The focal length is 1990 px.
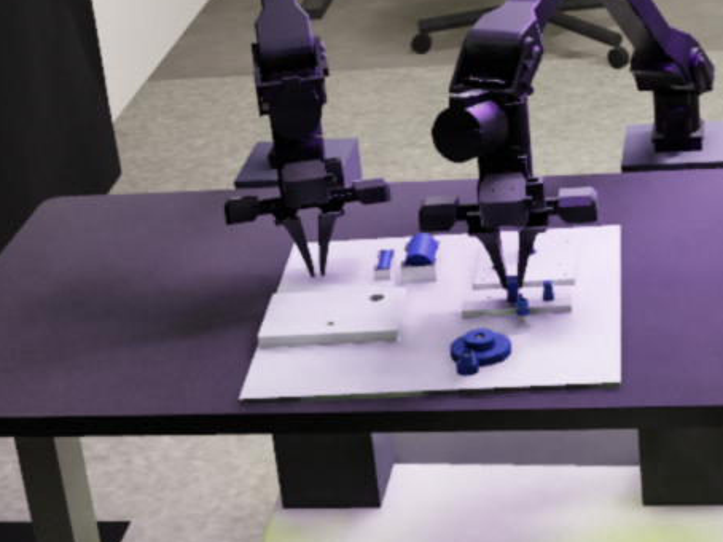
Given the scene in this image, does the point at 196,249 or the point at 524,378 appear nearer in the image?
the point at 524,378

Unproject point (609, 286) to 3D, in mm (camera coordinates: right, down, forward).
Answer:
(268, 16, 2158)

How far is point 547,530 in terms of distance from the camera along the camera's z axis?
2.670 metres

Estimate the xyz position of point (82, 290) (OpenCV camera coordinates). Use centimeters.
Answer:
(-32.6, 2.3, 232.1)

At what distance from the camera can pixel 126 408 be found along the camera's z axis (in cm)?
203.8

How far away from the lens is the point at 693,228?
2.286 meters

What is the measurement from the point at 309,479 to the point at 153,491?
781 mm

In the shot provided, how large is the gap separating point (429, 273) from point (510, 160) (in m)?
0.202

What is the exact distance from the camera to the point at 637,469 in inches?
109.66

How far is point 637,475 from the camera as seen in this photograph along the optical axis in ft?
9.087

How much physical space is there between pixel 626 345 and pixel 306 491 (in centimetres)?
84.3

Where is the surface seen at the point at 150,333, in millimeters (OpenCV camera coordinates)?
(-232, 69, 2194)

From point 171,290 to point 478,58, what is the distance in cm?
47.9

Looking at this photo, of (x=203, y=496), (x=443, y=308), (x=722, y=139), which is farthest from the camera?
(x=203, y=496)

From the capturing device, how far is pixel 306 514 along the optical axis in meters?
2.776

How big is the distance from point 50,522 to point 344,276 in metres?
0.491

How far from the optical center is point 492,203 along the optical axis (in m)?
2.027

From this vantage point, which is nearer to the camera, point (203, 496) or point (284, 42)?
point (284, 42)

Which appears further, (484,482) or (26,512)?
(26,512)

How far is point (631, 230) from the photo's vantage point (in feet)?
7.550

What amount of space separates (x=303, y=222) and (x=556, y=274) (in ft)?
1.270

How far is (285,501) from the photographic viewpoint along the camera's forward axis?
2786 millimetres

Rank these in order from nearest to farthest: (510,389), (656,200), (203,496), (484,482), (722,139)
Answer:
(510,389) → (656,200) → (722,139) → (484,482) → (203,496)
